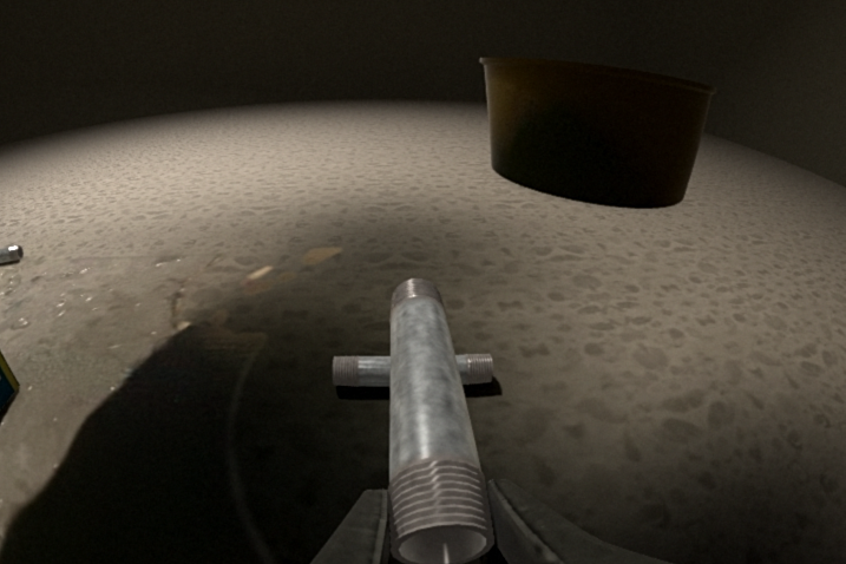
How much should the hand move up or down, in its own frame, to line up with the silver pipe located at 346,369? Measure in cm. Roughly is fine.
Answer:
Down: 4 cm.
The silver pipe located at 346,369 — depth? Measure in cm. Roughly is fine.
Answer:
Around 23 cm.
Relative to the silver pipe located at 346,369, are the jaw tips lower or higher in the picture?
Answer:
Lower.
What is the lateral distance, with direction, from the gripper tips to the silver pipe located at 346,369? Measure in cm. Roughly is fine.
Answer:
Left: 4 cm.
